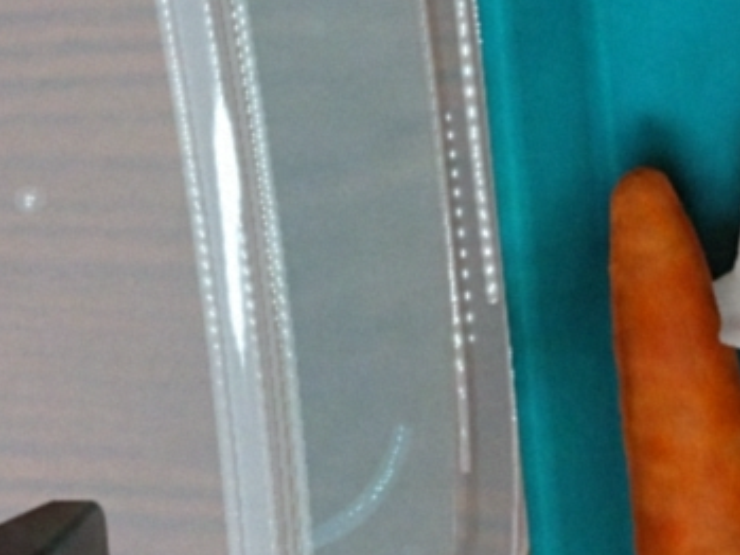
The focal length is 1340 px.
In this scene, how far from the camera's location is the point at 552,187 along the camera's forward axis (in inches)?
8.59

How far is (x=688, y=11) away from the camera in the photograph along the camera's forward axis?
0.215 meters

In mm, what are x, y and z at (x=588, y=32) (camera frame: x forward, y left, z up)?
(221, -36, 40)

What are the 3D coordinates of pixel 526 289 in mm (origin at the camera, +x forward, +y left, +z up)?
(217, -26, -2)

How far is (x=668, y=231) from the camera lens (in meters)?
0.206

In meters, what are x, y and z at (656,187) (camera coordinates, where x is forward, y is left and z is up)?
(0.207, -0.045, 0.014)

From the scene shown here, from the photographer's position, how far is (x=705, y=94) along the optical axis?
21.6 centimetres

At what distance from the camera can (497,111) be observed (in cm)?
21.4

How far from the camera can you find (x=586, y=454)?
0.736 feet

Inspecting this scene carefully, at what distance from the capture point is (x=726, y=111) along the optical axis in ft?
0.706

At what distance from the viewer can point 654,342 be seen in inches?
8.09

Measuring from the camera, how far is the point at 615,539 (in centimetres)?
22.9
